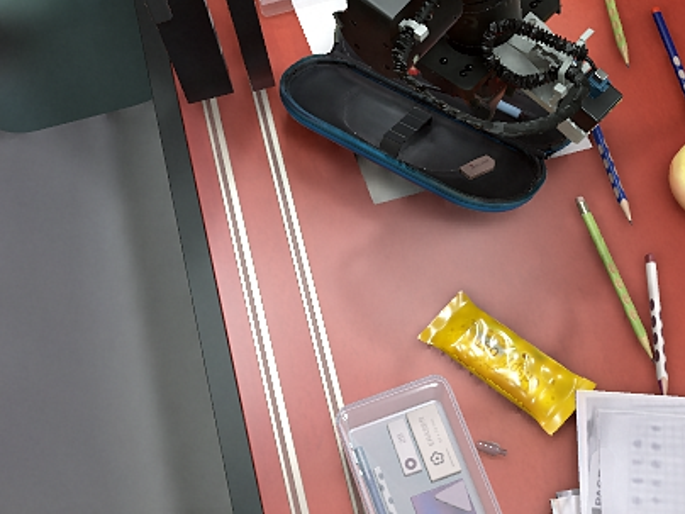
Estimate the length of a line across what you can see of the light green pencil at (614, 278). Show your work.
Real size ≈ 14.4 cm
Endpoints: (578, 197), (653, 362)
Apparent size = √((653 - 578)² + (362 - 197)²) = 181 px
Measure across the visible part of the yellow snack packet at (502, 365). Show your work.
Real size ≈ 4.4 cm
Endpoints: (489, 384), (523, 339)
Apparent size = √((523 - 489)² + (384 - 339)²) = 56 px
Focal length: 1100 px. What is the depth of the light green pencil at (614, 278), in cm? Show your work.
Distance from the camera = focal length × real size / apparent size = 1100 × 14.4 / 181 = 87.5 cm
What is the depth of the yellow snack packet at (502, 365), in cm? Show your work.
Distance from the camera = focal length × real size / apparent size = 1100 × 4.4 / 56 = 86.4 cm
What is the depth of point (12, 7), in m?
1.59
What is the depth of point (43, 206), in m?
1.82
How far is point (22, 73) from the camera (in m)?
1.74
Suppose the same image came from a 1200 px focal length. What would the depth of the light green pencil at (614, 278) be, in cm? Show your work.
Distance from the camera = focal length × real size / apparent size = 1200 × 14.4 / 181 = 95.5 cm
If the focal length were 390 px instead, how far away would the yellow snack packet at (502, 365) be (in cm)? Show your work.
Distance from the camera = focal length × real size / apparent size = 390 × 4.4 / 56 = 30.6 cm
